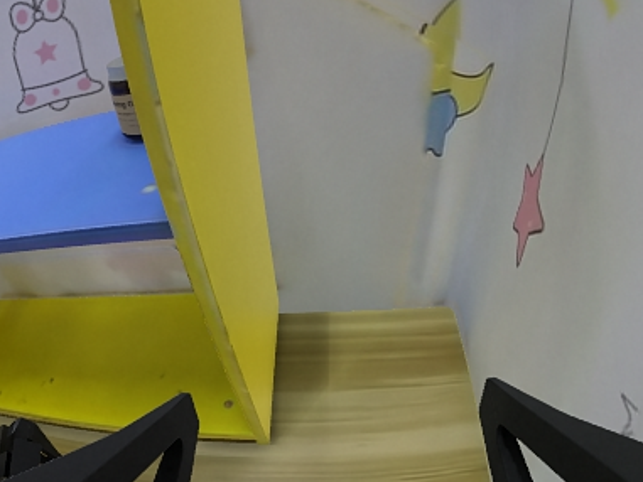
**Question:** lateral/vertical alignment correction for the surface at (237, 423)
[A] 9.3 cm left; 22.1 cm up
[B] 9.3 cm left; 22.1 cm down
[C] 9.3 cm right; 22.1 cm up
[D] 9.3 cm right; 22.1 cm down
**Answer:** [B]

**Question:** which way to nudge the arm for the surface at (85, 418), left or right
[A] left
[B] right
**Answer:** [A]

**Question:** I need to point straight at the surface at (54, 174). How much left/right, how much up/down?
[A] 21.7 cm left; 5.0 cm up
[B] 21.7 cm right; 5.0 cm down
[C] 21.7 cm right; 5.0 cm up
[D] 21.7 cm left; 5.0 cm down
**Answer:** [A]

**Question:** In its own camera frame, must the tool tip rise or drop to point straight at the surface at (85, 418)?
[A] down
[B] up
**Answer:** [A]

**Question:** The surface at (85, 418): still ahead of the fingertips after they advance 10 cm in the direction they face?
[A] Yes
[B] No
**Answer:** [A]

**Question:** What is the projected distance from the fingertips to the surface at (54, 174) along the approach direction?
[A] 8.2 cm
[B] 17.2 cm
**Answer:** [B]

